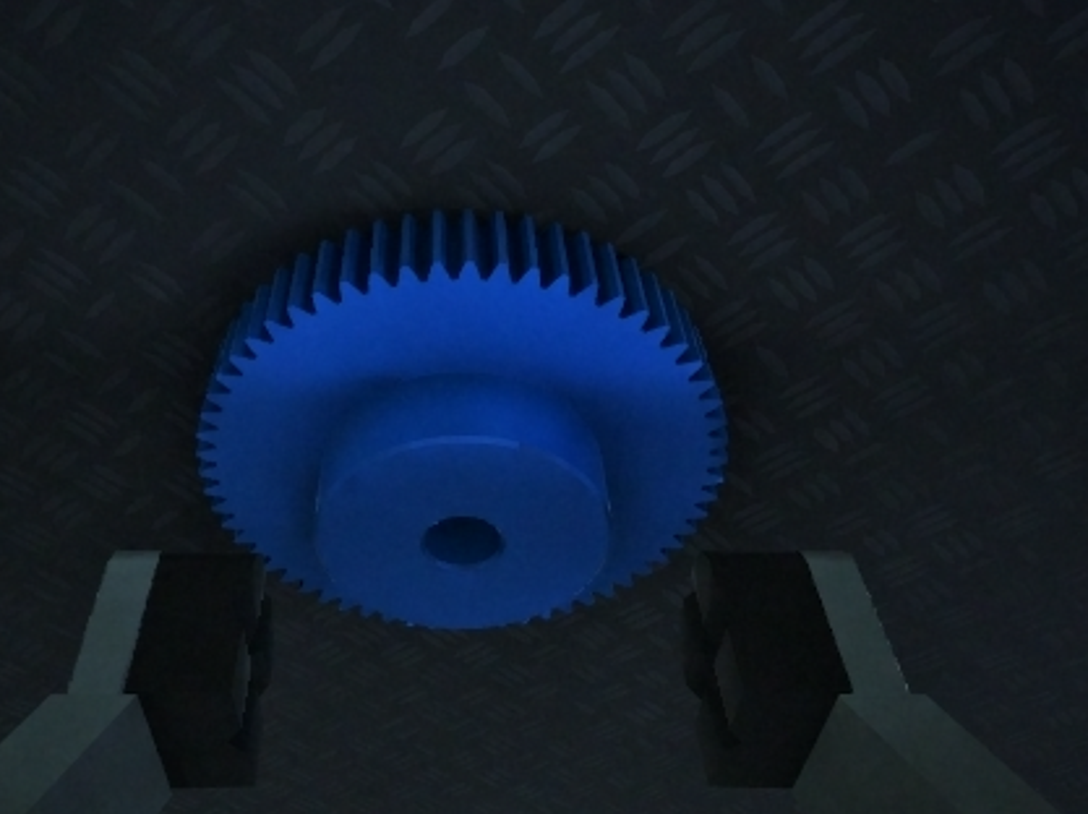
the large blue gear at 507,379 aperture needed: 5.9 centimeters.
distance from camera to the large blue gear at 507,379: 10.7 centimeters.
